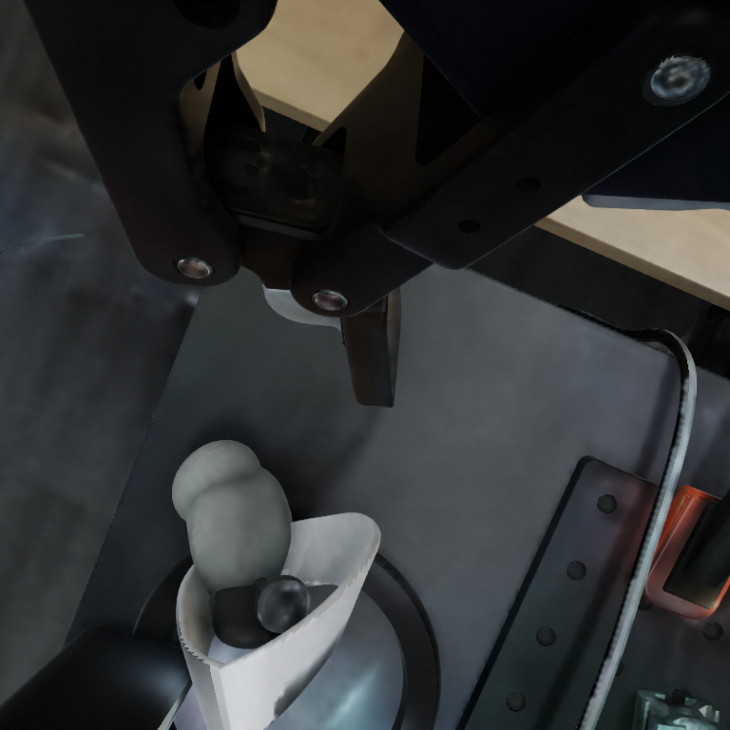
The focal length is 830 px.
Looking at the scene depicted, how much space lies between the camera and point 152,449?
301 millimetres

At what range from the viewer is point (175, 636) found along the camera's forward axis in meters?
0.303

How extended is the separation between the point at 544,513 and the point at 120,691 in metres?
0.152

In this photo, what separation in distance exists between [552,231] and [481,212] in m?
0.244

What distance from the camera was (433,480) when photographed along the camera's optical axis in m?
0.297

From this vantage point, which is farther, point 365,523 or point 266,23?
point 365,523

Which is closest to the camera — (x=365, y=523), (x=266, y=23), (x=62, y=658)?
(x=266, y=23)

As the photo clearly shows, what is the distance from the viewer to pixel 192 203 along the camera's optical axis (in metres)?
0.100

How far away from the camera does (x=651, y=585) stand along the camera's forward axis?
27.4 cm

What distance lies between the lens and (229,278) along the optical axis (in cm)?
11.4

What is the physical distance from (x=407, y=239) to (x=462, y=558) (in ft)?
0.725

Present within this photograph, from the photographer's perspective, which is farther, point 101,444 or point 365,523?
point 101,444

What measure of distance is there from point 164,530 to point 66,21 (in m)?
0.248

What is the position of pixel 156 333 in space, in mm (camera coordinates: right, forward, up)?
(-266, 1060, 41)

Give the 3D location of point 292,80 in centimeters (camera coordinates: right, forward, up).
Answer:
(-2.7, 30.7, 10.5)

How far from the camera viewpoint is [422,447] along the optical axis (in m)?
0.296

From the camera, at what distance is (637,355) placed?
0.957ft

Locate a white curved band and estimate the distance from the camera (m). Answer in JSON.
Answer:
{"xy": [246, 597], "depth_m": 0.240}
